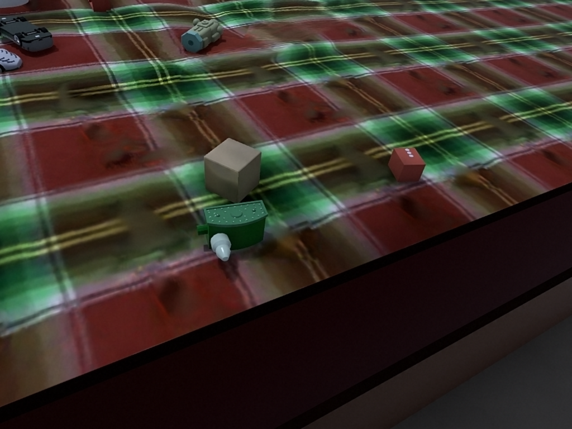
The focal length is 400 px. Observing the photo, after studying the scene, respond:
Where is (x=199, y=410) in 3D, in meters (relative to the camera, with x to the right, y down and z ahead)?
(-0.055, 0.123, 0.253)

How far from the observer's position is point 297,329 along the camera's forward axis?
0.800ft

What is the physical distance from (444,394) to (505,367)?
15.4cm

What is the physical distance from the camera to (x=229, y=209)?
21.6 centimetres

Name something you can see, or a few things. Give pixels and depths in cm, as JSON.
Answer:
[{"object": "beige cube", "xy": [225, 161], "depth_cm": 23.7}, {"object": "black toy car", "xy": [24, 34], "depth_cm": 35.4}, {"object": "small red cube", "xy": [412, 166], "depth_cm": 27.5}]

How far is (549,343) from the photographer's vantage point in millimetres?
814

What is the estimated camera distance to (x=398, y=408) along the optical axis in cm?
56.5

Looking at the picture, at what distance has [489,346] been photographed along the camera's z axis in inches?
23.30

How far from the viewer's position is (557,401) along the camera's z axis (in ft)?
2.386

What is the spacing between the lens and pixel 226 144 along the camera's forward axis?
0.819 ft

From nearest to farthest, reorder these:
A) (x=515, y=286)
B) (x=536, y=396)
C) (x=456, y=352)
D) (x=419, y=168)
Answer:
(x=419, y=168) → (x=515, y=286) → (x=456, y=352) → (x=536, y=396)

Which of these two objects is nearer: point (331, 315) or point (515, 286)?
point (331, 315)

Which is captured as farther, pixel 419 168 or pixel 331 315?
pixel 419 168

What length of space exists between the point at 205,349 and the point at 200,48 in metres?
0.306

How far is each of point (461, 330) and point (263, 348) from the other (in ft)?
1.027

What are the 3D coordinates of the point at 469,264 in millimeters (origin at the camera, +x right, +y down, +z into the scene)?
(148, 40, 324)

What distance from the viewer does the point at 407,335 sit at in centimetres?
37.5

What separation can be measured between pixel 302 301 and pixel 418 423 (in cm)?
58.4
